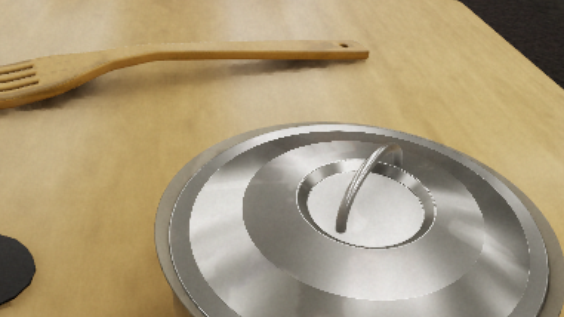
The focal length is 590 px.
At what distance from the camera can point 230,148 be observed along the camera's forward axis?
203 mm

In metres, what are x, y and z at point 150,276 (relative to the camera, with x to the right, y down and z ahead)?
(-0.051, 0.046, 0.232)

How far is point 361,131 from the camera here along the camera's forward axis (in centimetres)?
22.0

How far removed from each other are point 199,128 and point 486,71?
239 millimetres

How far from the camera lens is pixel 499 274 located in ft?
0.504

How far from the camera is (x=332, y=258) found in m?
0.150

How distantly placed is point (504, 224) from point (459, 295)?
38 millimetres

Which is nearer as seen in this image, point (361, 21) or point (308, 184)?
point (308, 184)

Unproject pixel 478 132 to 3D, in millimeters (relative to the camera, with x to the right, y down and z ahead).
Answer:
(123, -16, 358)

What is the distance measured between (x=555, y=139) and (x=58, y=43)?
33.7 centimetres

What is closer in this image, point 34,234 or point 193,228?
point 193,228

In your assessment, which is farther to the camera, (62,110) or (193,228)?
(62,110)

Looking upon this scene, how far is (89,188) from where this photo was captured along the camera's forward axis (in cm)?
27.8

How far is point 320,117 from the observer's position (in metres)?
0.358

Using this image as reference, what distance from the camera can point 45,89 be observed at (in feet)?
1.102

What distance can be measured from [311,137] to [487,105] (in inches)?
8.93

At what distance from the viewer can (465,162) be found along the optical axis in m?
0.206
